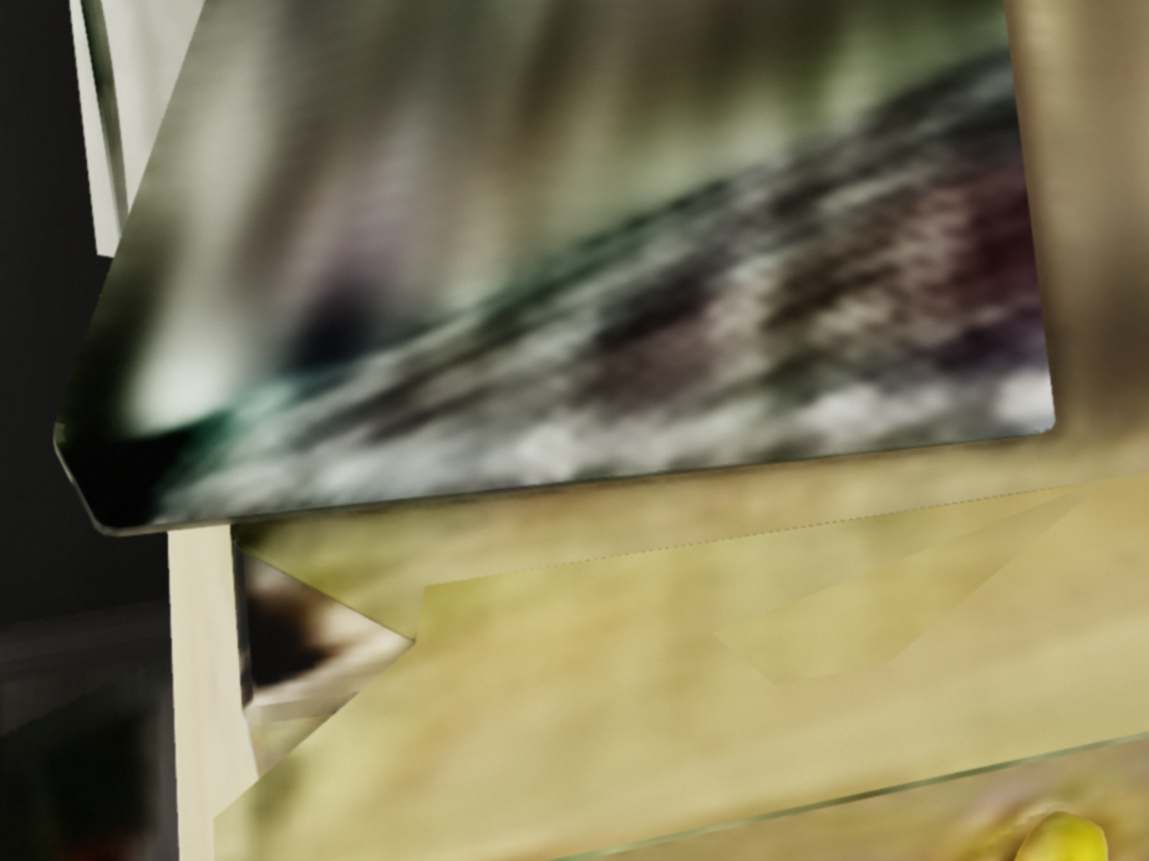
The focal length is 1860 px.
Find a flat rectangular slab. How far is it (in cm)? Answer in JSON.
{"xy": [762, 167], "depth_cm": 53.4}
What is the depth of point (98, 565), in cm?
197.6
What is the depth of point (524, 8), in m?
0.61
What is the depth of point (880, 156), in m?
0.54
